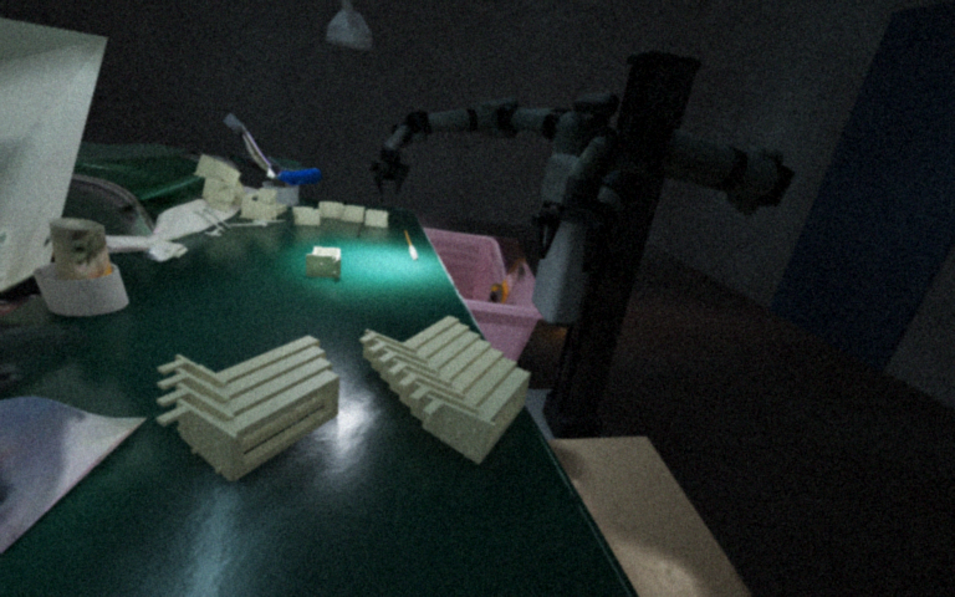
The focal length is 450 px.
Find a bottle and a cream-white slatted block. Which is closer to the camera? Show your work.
Bottle: pixel (81, 253), depth ~ 56.7 cm
Cream-white slatted block: pixel (485, 434), depth ~ 42.3 cm
Depths: 42.3 < 56.7
Answer: cream-white slatted block
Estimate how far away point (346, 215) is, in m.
1.23
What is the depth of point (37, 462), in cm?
34.1
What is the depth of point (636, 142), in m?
0.66
